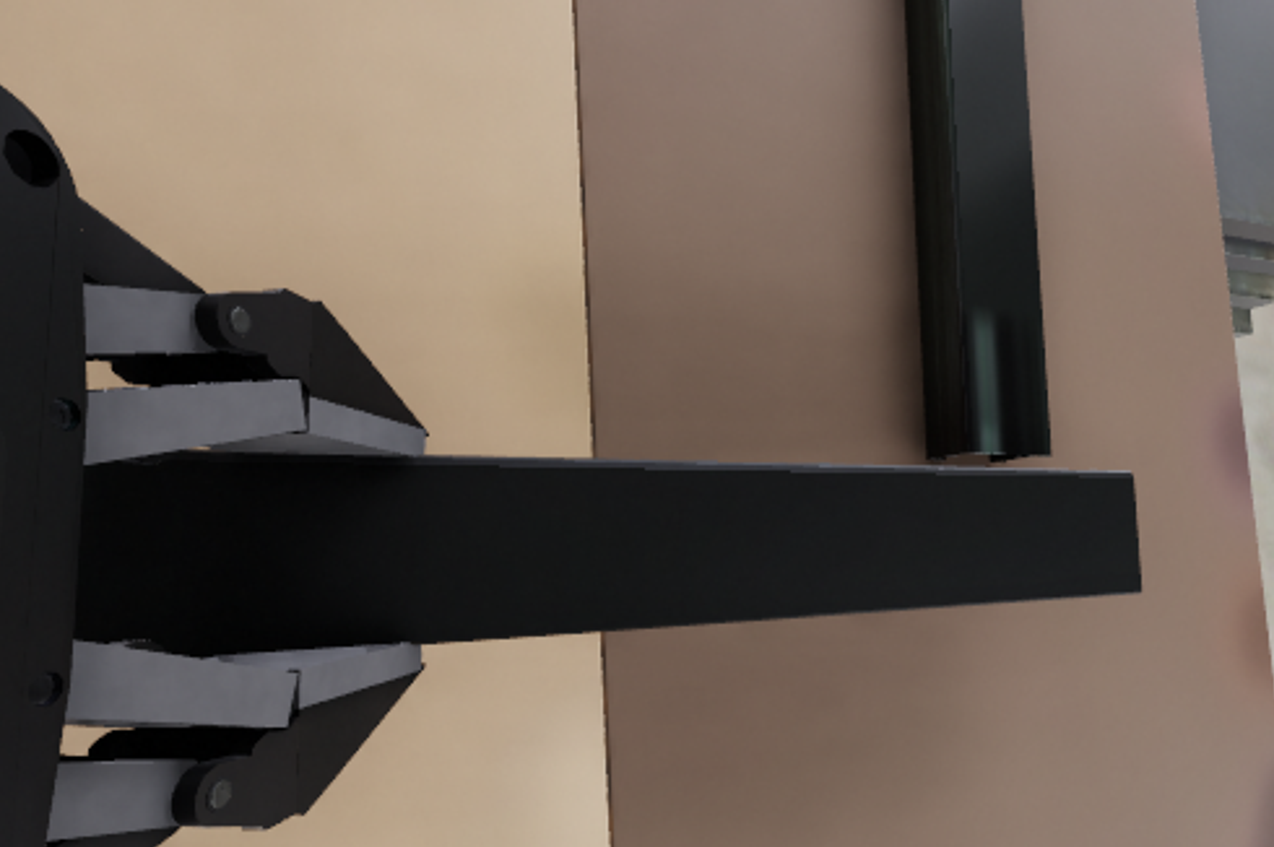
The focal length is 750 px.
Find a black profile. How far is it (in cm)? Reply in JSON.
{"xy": [375, 531], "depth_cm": 14.8}
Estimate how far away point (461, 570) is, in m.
0.153
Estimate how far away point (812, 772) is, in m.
0.243
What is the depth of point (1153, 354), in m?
0.329
